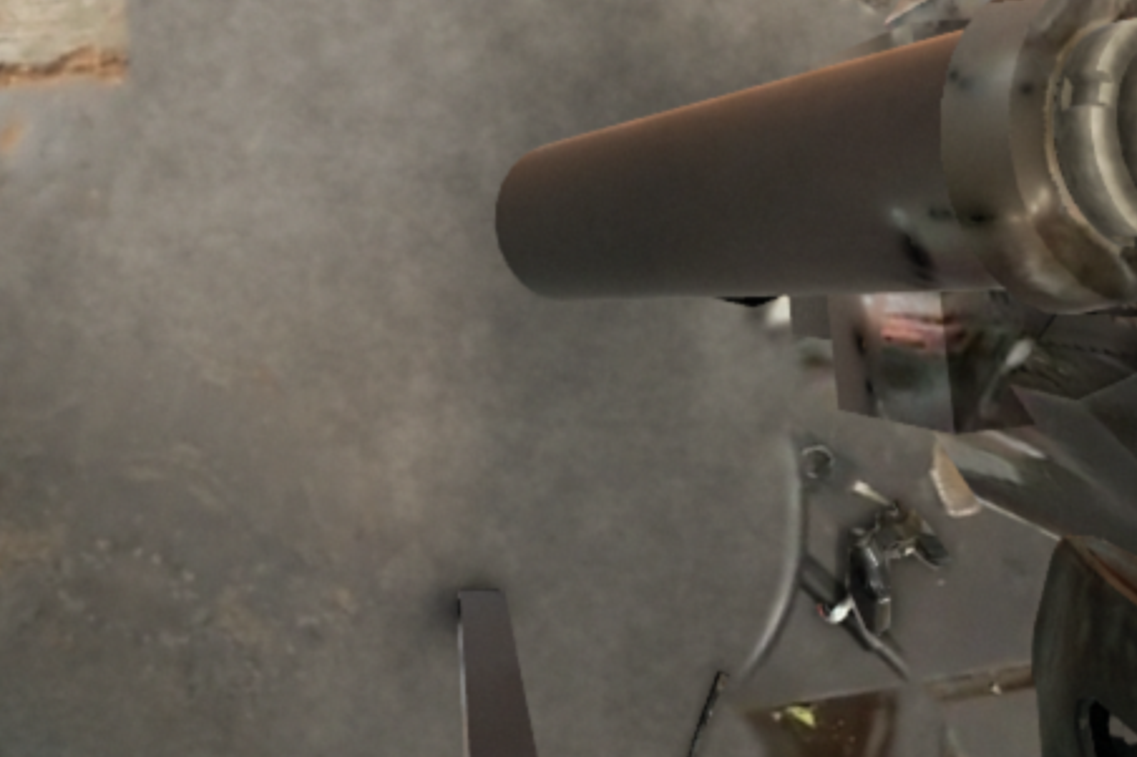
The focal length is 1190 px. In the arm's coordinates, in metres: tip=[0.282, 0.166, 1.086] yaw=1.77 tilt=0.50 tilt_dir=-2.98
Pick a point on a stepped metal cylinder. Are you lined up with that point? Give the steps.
Stepped metal cylinder: pixel (1130, 84)
Going straight down, the gripper lands at: (439, 303)
Gap right in the picture ≈ 0.116 m
Gap up in the picture ≈ 0.057 m
Picture right, in the arm's axes = (cos(yaw), sin(yaw)) = (cos(1.77), sin(1.77)) = (-0.198, 0.980)
Picture up, in the arm's axes = (-sin(yaw), cos(yaw)) = (-0.980, -0.198)
Move = gap right * picture right + gap up * picture up = 0.116 * (-0.198, 0.980) + 0.057 * (-0.980, -0.198) = (-0.079, 0.102) m
Goal = tip + move = (0.282, 0.166) + (-0.079, 0.102) = (0.203, 0.268) m
Distance to move = sqrt((-0.079)^2 + 0.102^2) = 0.129 m
Lined up (within 0.02 m)? 0.129 >= 0.02, so no
